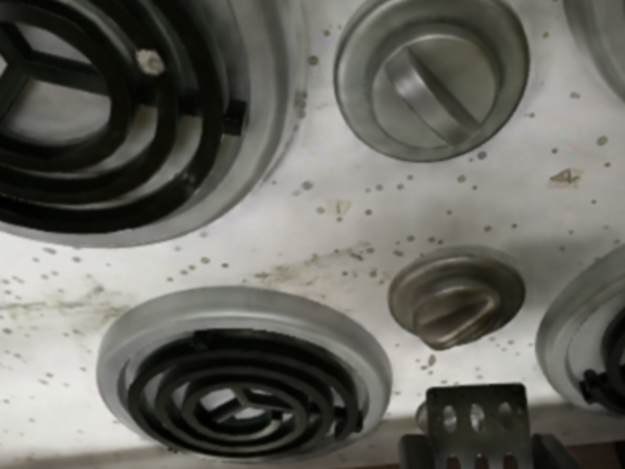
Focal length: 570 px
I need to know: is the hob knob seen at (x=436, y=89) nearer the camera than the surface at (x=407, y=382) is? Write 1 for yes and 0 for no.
1
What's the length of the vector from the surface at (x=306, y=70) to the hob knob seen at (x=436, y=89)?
about 0.038 meters
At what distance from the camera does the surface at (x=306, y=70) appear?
about 0.162 meters
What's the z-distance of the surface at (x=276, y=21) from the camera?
about 0.144 meters
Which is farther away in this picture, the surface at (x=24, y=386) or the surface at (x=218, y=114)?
the surface at (x=24, y=386)
